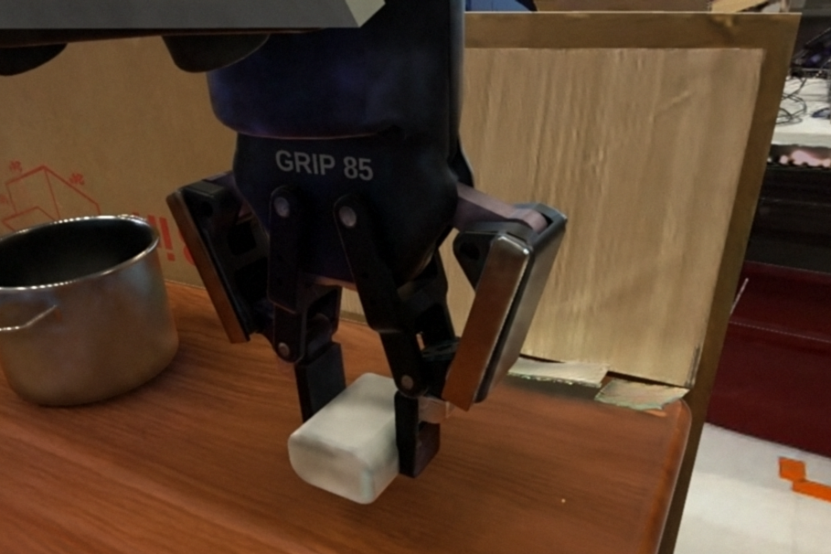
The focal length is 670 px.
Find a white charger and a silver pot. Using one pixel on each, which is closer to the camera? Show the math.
White charger: at (338, 437), depth ≈ 23.7 cm
Silver pot: at (53, 280), depth ≈ 39.0 cm
Comparison: 23.7 < 39.0
Closer: white charger
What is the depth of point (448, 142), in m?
0.187
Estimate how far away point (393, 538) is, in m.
0.253
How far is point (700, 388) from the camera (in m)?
0.328
